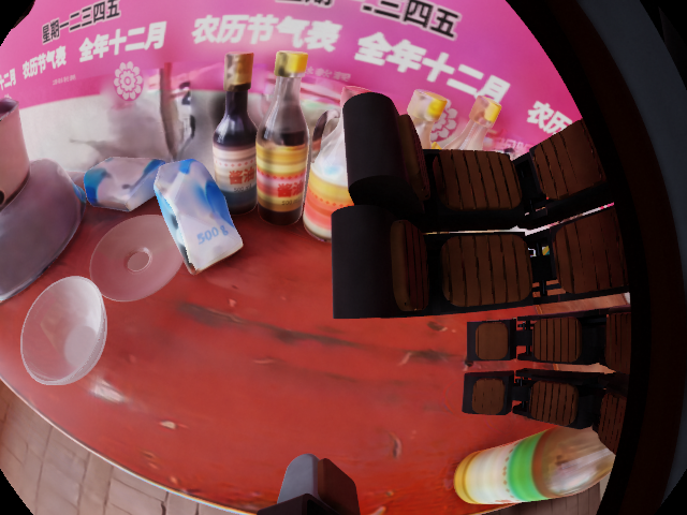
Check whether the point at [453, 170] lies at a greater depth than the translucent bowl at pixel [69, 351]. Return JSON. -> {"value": false}
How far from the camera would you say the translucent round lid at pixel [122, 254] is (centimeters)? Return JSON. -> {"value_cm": 30.1}
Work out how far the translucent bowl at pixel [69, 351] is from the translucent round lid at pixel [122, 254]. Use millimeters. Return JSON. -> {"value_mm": 154}
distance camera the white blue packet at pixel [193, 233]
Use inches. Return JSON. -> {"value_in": 11.8}
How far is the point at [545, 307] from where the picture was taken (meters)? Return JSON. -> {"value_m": 0.430}
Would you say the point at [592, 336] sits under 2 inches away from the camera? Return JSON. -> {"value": false}
